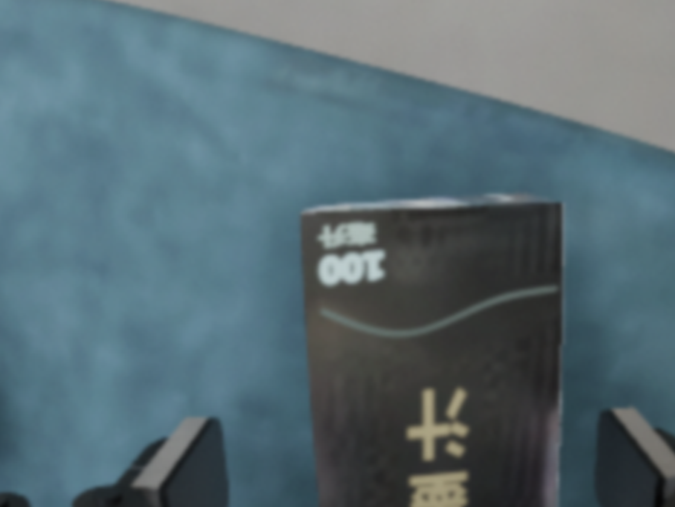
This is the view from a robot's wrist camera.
Seen from the camera, the black box at column 453, row 499 lies at a depth of 13.3cm.
Measured from the camera, the point at column 354, row 4 is 87.2cm away.
The camera sees the point at column 343, row 346 at a depth of 13.0cm.
The estimated depth of the point at column 404, row 311 from the camera is 12.8cm.
The range offset of the point at column 624, row 62 beyond the point at column 476, row 404 is 71.7cm.
The distance from the camera to the point at column 502, row 273 comes out to 12.6cm.
Looking through the camera, the point at column 349, row 354 is about 13.0cm away.
